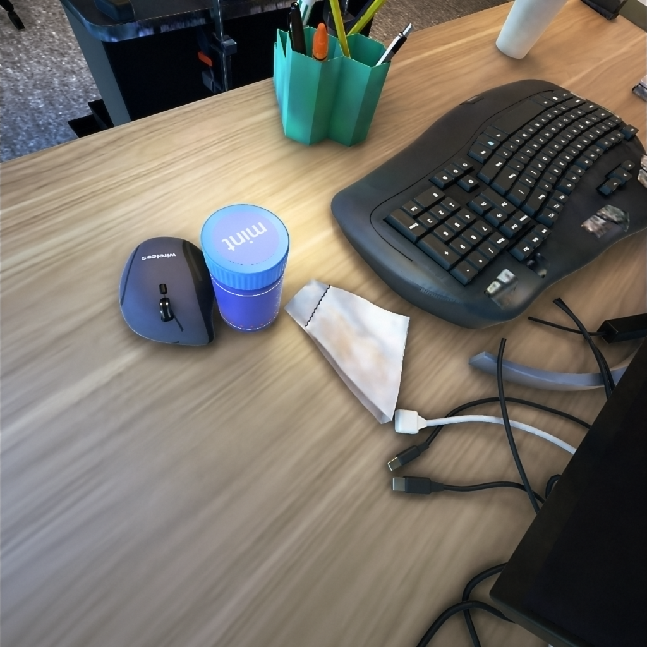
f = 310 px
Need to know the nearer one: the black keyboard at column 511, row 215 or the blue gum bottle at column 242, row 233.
the blue gum bottle
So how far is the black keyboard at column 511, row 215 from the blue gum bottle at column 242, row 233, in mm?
288 mm
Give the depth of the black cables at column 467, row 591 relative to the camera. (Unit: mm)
220 mm
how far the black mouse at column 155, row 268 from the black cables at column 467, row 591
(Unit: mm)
327 mm
